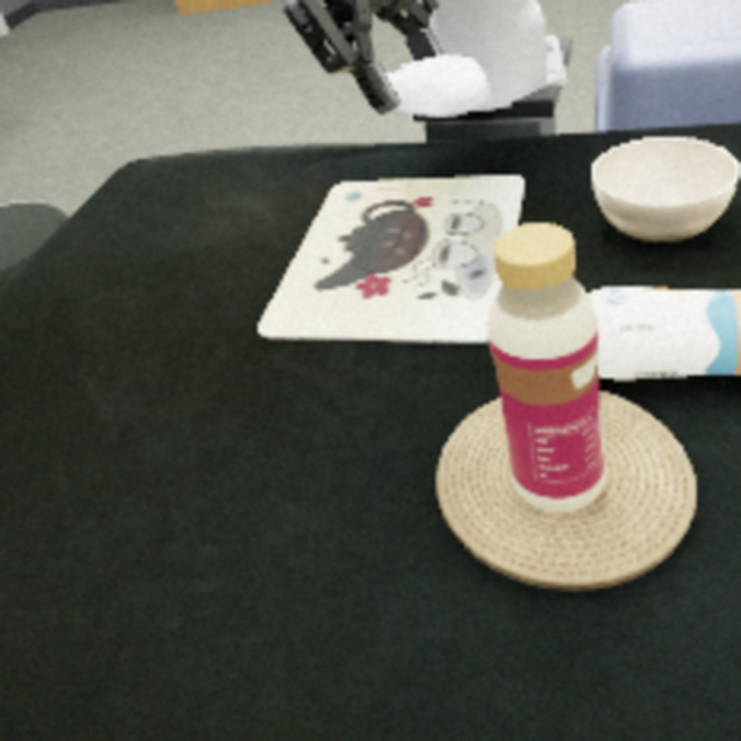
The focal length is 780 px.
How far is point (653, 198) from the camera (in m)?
0.717
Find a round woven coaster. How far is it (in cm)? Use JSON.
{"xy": [526, 548], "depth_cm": 45.0}
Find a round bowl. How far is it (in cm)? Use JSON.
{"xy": [688, 182], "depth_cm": 70.4}
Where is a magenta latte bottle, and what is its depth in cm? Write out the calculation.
Location: (561, 443)
Edge pixels: (503, 397), (597, 392)
Size in the image = √((597 - 503)² + (397 - 392)²) = 94 px
Real size ≈ 5.0 cm
Depth = focal length × real size / size in the image = 780 × 5.0 / 94 = 41.5 cm
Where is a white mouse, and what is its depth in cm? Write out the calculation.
Location: (434, 84)
Edge pixels: (395, 87), (489, 87)
Size in the image = 489 - 395 = 94 px
Real size ≈ 7.0 cm
Depth = focal length × real size / size in the image = 780 × 7.0 / 94 = 58.1 cm
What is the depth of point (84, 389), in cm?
66.3
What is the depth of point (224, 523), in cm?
52.0
